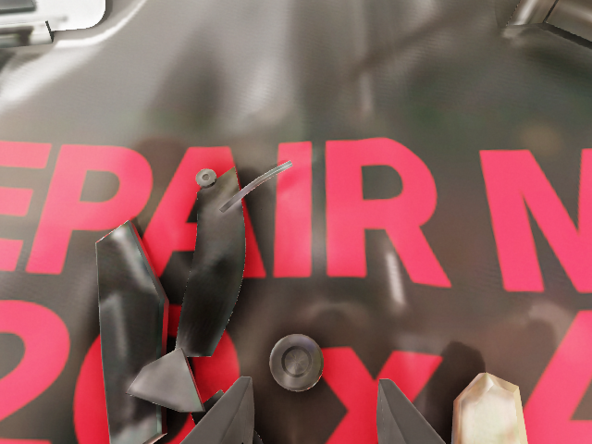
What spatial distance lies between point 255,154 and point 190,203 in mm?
32

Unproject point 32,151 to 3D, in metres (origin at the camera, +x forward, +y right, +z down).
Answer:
(0.174, -0.109, -0.029)

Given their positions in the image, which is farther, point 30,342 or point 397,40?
point 397,40

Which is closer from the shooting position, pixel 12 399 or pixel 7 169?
pixel 12 399

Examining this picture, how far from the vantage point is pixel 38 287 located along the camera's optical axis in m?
0.151

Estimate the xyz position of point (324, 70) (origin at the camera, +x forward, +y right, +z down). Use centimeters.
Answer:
(18.1, 1.2, -6.5)

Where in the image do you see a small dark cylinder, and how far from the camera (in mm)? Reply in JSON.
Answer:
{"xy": [305, 368], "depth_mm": 128}

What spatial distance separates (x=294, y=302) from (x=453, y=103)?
104mm

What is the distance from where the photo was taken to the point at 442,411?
12.7 centimetres

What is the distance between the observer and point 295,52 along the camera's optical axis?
187 mm

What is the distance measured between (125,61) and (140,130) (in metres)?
0.040

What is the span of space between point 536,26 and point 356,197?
0.120m

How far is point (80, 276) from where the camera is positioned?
15.2 centimetres

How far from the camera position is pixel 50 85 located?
7.40 inches

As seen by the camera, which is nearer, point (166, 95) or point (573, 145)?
point (573, 145)

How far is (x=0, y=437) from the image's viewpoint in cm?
13.2

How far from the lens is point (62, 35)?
200 mm

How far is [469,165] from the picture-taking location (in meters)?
0.160
